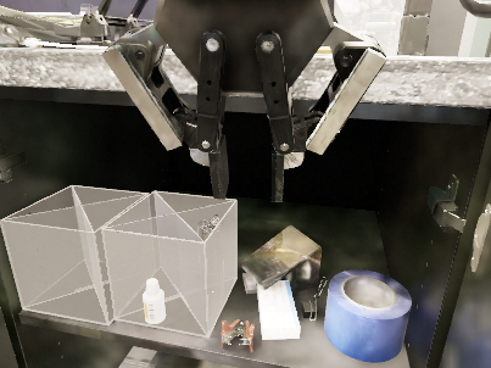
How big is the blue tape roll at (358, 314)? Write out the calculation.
Physical size ≈ 12.9 cm
Opposite edges: (356, 359), (375, 271)
Size in pixels = √((375 - 356)² + (359 - 271)²) = 90 px
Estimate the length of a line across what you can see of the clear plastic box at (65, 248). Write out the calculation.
Physical size ≈ 22.0 cm
Opposite edges: (53, 315), (78, 185)
Size in pixels = √((78 - 53)² + (315 - 185)²) = 132 px
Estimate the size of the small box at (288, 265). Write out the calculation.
Physical size ≈ 12.3 cm
Opposite edges: (260, 288), (317, 244)
Size in pixels = √((317 - 260)² + (288 - 244)²) = 72 px
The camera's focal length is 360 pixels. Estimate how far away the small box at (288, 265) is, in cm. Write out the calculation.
Distance = focal length × physical size / size in pixels = 360 × 12.3 / 72 = 61.5 cm
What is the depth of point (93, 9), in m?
0.835
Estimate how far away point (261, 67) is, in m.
0.169
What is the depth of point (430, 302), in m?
0.423
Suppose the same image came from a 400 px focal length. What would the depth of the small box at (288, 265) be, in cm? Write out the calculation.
Distance = focal length × physical size / size in pixels = 400 × 12.3 / 72 = 68.3 cm
